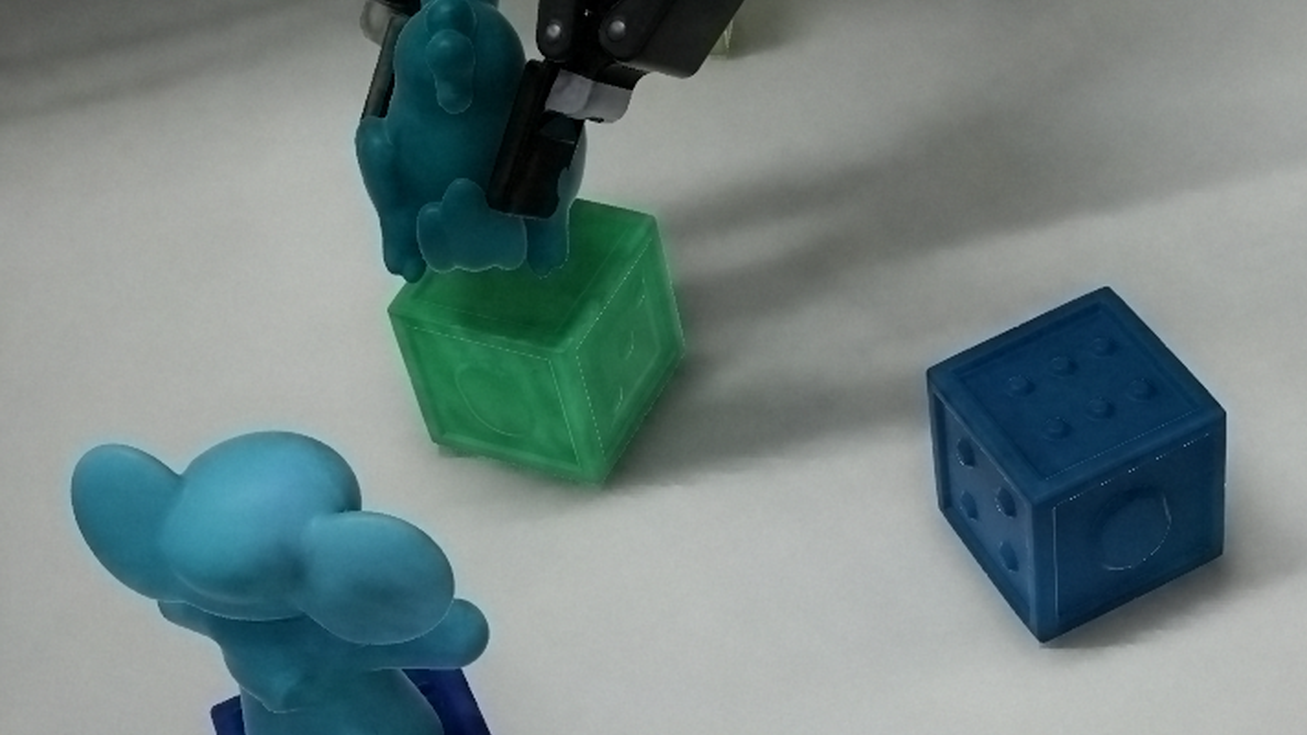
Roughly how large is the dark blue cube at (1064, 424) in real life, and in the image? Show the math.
True span: about 7.5 cm
Opposite edges: (1016, 327), (1148, 593)
Span in pixels = sqrt((1148 - 1016)^2 + (593 - 327)^2) = 297 px
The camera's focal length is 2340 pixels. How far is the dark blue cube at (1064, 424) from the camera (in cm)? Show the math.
Depth = focal length * true span / span in pixels = 2340 * 7.5 / 297 = 59.1 cm
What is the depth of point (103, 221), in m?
0.733
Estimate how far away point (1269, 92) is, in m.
0.732
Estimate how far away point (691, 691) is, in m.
0.585
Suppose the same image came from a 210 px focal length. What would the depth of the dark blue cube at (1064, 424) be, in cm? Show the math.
Depth = focal length * true span / span in pixels = 210 * 7.5 / 297 = 5.3 cm
